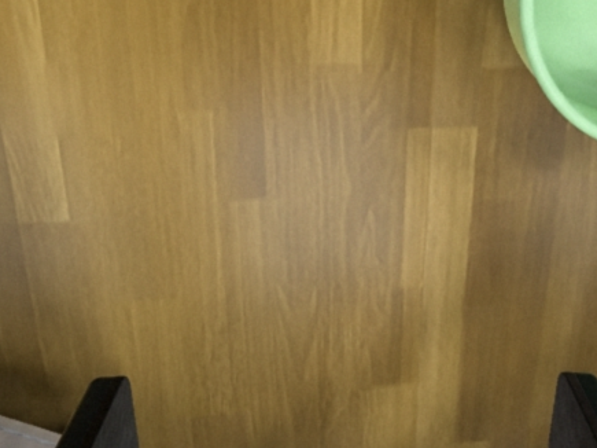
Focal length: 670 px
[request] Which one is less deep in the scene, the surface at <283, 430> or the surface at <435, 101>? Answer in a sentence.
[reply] Depth-wise, of the surface at <283, 430> and the surface at <435, 101>, the nearer is the surface at <435, 101>.
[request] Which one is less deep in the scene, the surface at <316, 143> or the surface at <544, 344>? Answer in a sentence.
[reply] Depth-wise, of the surface at <316, 143> and the surface at <544, 344>, the nearer is the surface at <316, 143>.
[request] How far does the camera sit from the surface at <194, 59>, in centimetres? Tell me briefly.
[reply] The depth at the surface at <194, 59> is 34.8 cm.
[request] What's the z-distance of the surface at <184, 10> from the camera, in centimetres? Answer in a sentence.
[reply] The camera sees the surface at <184, 10> at a depth of 33.7 cm.
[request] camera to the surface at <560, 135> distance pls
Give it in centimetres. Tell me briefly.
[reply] The surface at <560, 135> sits 37.8 cm from the camera.
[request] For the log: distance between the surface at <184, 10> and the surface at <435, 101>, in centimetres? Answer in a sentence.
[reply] Going straight from the surface at <184, 10> to the surface at <435, 101> covers 14.2 cm.
